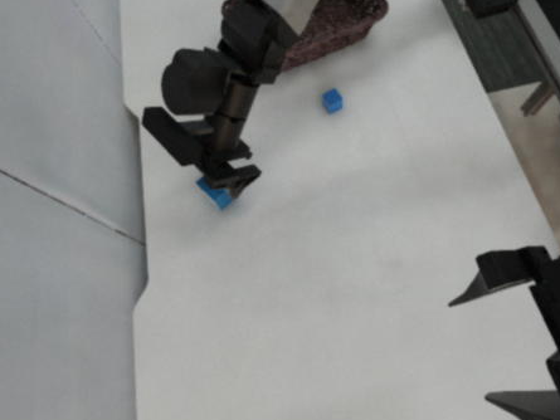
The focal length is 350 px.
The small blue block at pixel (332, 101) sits 65.4 cm from the camera.
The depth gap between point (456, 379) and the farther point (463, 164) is 11.3 cm.
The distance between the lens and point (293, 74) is 72.2 cm.
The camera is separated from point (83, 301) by 48.0 cm.
